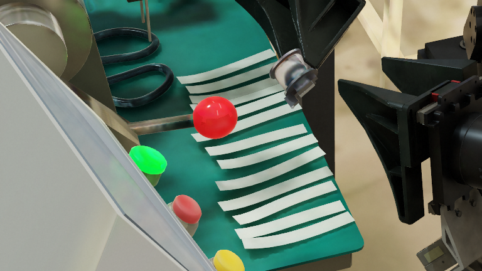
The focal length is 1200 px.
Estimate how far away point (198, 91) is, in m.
1.121
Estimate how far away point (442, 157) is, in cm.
89.2
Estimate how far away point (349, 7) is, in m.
1.023
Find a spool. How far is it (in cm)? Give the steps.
Pixel: (292, 66)
Endpoints: (278, 59), (306, 92)
Apparent size = sqrt((306 - 278)^2 + (92 - 59)^2) = 43 px
True size: about 3.6 cm
Distance = focal length * true size / apparent size = 1200 * 3.6 / 43 = 100.5 cm
